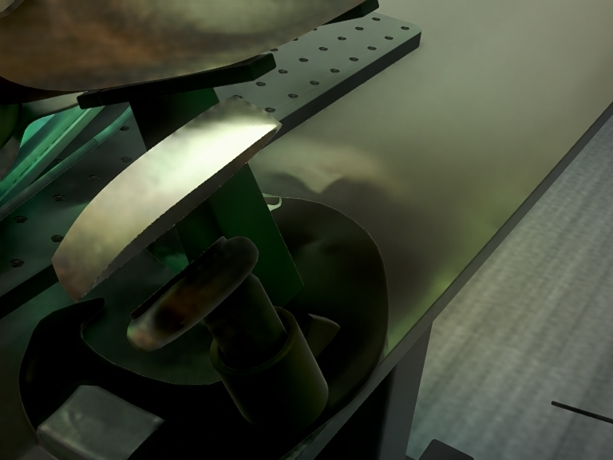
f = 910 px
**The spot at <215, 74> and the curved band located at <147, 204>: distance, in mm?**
Approximately 54 millimeters

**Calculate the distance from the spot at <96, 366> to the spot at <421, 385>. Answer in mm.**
Approximately 1278 millimeters

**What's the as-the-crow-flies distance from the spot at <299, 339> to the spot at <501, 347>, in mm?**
Approximately 1418 millimeters

